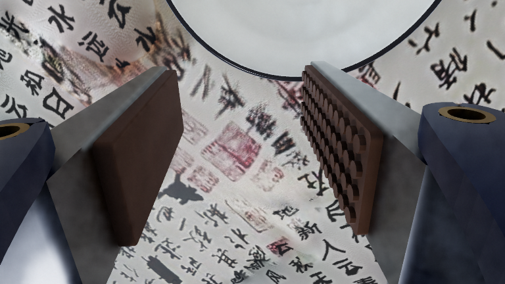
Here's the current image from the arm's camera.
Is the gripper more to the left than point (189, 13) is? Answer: nope
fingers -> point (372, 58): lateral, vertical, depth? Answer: right by 5.2 centimeters, up by 0.7 centimeters and forward by 2.8 centimeters
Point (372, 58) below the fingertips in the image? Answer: nope
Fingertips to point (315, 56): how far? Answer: around 5.7 centimeters
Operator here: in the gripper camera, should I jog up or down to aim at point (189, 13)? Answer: up
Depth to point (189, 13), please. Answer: around 13.1 centimeters
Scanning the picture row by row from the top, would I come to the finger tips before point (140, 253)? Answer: yep
